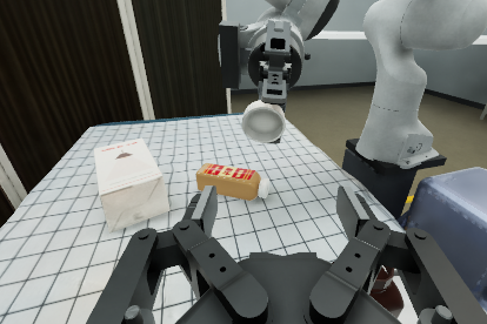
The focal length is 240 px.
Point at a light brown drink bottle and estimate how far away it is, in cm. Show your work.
Position in the image: (227, 179)
Edge pixels: (195, 176), (258, 186)
Size in pixels = √((258 − 195)² + (186 − 176)²) = 64 px
Physical size ≈ 14.0 cm
Distance from the camera = focal length × physical size / size in pixels = 240 × 14.0 / 64 = 52.5 cm
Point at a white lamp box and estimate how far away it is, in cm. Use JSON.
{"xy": [122, 195], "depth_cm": 41.1}
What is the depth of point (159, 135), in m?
0.79
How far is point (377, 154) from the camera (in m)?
0.63
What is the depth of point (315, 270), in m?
0.10
